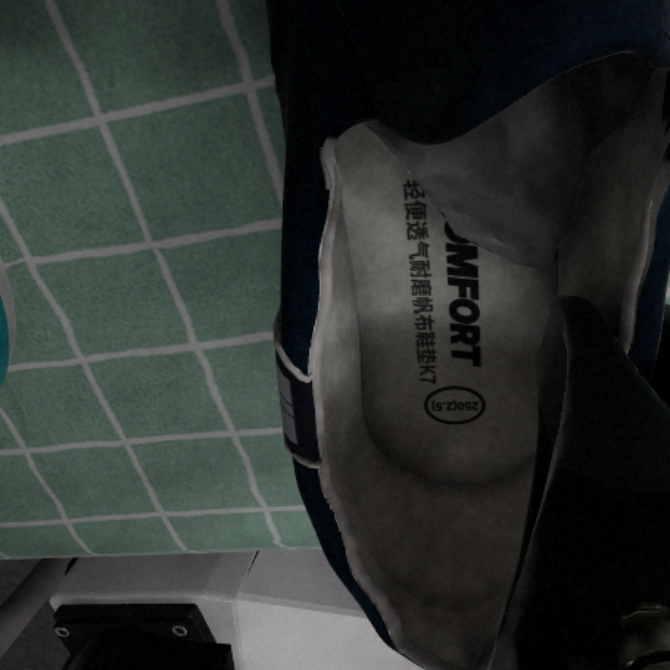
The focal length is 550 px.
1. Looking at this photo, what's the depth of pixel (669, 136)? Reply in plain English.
The distance from the camera to pixel (669, 136) comes out to 7.1 centimetres.
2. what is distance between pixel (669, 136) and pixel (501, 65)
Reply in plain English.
The segment joining pixel (669, 136) and pixel (501, 65) has a length of 4.1 centimetres.
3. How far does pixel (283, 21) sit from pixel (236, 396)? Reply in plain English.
Going straight from pixel (236, 396) to pixel (283, 21) covers 14.3 centimetres.
